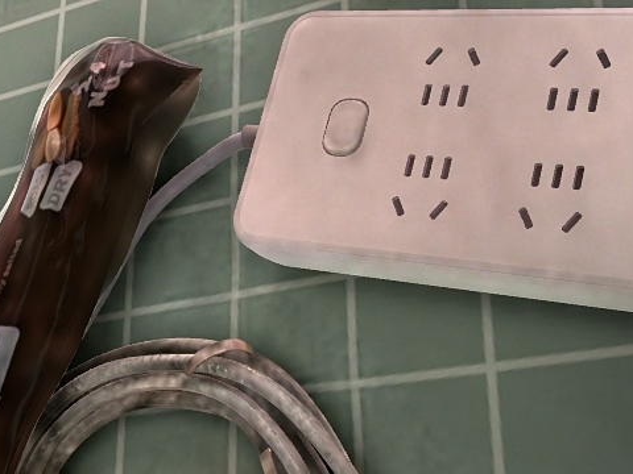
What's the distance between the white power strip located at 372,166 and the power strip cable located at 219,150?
about 8.0 cm
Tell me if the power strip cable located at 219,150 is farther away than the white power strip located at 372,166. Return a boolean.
true
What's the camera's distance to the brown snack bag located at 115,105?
about 38.1 cm
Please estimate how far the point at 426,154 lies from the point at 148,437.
about 14.7 cm
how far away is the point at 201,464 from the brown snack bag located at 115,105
about 13.7 cm
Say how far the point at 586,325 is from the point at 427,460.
about 6.5 cm
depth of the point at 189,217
about 39.4 cm
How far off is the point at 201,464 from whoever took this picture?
about 35.5 cm
